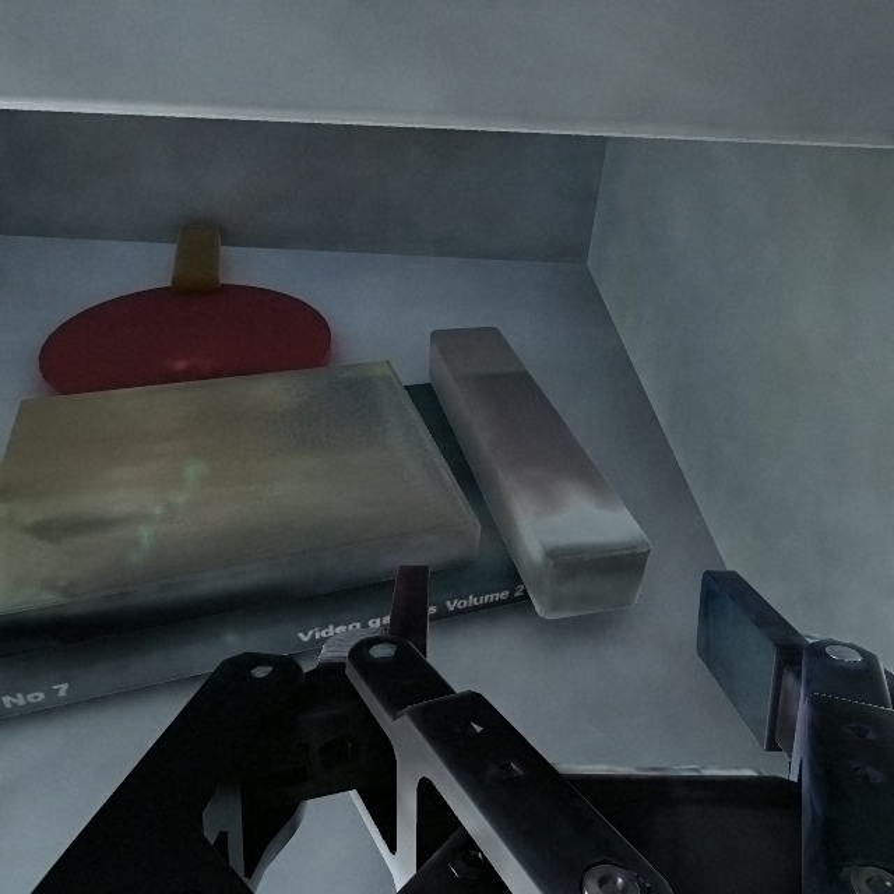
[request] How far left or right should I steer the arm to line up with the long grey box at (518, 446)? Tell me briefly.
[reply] 2 millimeters to the left, roughly.
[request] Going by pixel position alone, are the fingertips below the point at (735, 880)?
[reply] No.
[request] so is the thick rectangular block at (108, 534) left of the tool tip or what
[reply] Yes
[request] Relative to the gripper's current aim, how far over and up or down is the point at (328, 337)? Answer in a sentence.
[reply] That's 93 millimeters to the left and 46 millimeters up.
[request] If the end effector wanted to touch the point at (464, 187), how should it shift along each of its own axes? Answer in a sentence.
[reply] Move 16 millimeters to the left, 142 millimeters up and 376 millimeters forward.
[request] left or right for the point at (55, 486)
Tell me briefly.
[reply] Left!
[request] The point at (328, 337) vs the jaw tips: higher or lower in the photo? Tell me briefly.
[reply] In the photo, the point at (328, 337) appears higher than the jaw tips.
